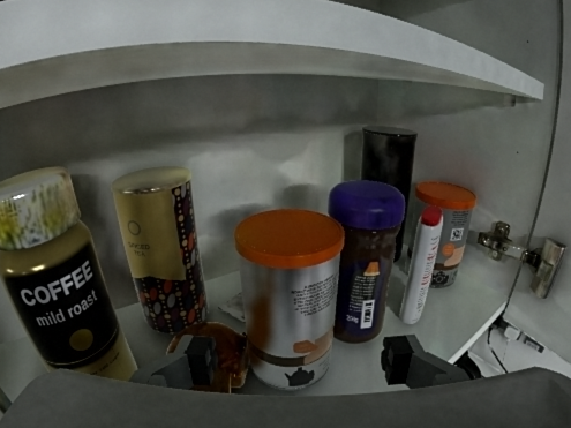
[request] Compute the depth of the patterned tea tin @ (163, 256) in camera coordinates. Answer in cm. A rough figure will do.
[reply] 27 cm.
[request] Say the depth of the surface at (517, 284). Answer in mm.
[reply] 323 mm.
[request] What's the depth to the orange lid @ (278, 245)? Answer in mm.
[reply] 206 mm.
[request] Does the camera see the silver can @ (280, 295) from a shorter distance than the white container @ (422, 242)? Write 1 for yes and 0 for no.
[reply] 1
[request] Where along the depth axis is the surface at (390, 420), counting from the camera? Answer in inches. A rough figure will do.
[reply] 3 in.
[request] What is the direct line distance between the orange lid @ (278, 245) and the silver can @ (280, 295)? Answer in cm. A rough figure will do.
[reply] 3 cm.
